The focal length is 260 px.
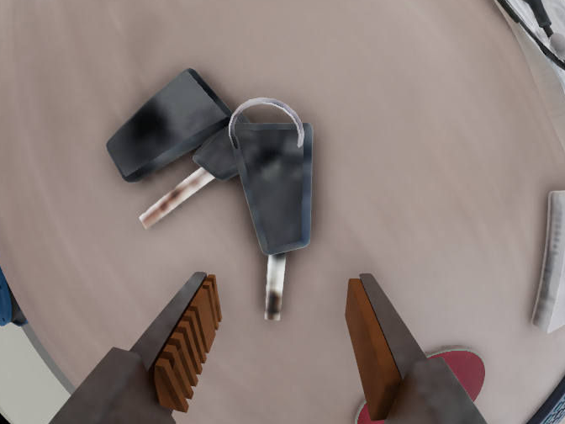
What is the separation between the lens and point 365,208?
108mm

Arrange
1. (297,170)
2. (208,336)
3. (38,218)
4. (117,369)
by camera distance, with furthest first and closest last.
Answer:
1. (38,218)
2. (297,170)
3. (208,336)
4. (117,369)

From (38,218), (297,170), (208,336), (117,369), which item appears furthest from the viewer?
(38,218)

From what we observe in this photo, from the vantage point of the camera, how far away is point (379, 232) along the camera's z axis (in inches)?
4.27

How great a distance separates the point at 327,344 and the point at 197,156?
0.103 metres

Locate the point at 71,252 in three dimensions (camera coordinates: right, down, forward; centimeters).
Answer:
(-12.2, 2.4, 11.6)

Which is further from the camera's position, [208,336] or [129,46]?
[129,46]

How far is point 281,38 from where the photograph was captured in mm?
102

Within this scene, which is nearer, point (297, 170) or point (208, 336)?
point (208, 336)

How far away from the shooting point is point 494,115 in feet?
0.328

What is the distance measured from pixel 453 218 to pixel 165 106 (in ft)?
0.456

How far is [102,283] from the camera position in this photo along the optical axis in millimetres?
117

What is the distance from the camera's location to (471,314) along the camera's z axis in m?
0.111

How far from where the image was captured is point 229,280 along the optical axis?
0.113m

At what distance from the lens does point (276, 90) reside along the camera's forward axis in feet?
0.343

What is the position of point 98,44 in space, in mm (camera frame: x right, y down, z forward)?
(-109, -95, 105)

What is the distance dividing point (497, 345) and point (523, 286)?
4.1 centimetres

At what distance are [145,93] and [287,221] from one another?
0.302 feet

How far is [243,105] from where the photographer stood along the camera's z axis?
0.084 metres

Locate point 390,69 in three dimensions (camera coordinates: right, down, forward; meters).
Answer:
(0.049, -0.065, 0.101)

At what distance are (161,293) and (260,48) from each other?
12.4 centimetres

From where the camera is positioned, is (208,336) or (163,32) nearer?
(208,336)

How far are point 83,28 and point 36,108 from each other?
0.060m
